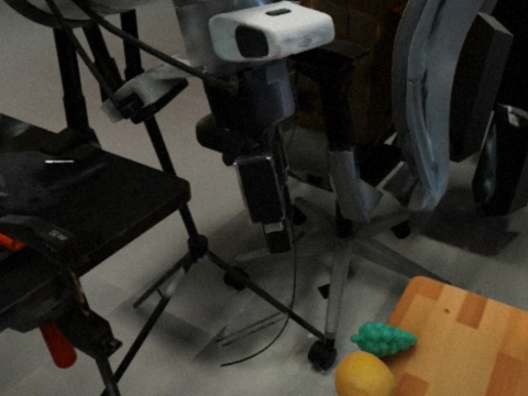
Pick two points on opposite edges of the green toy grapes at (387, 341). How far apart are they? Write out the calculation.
Physical size ≈ 6.2 cm
Endpoints: (358, 330), (405, 349)
Size in pixels = sqrt((405 - 358)^2 + (349 - 330)^2) = 51 px
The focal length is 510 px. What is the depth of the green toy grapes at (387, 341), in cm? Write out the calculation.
Distance from the camera = focal length * physical size / size in pixels = 510 * 6.2 / 51 = 62.0 cm
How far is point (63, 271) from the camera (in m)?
0.442
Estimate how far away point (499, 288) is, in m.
1.585
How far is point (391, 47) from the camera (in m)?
1.134
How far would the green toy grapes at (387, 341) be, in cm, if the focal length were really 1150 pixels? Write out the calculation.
Distance from the camera = focal length * physical size / size in pixels = 1150 * 6.2 / 51 = 139.8 cm
